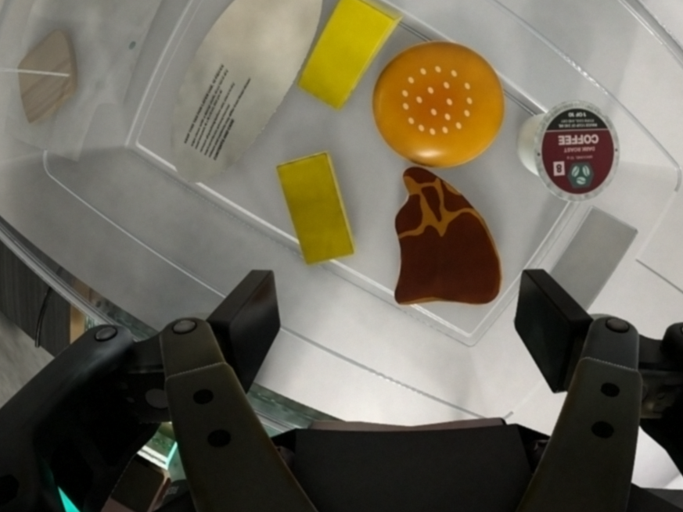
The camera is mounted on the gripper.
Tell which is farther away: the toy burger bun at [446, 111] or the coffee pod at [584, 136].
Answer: The toy burger bun.
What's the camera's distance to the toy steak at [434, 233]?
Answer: 8 in.
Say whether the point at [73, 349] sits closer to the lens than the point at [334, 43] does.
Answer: Yes.
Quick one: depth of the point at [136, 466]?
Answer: 21 in.
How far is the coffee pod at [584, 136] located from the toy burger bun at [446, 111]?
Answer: 3 in.
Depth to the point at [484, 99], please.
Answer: 7 in.
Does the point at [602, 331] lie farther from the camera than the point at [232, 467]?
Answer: Yes.
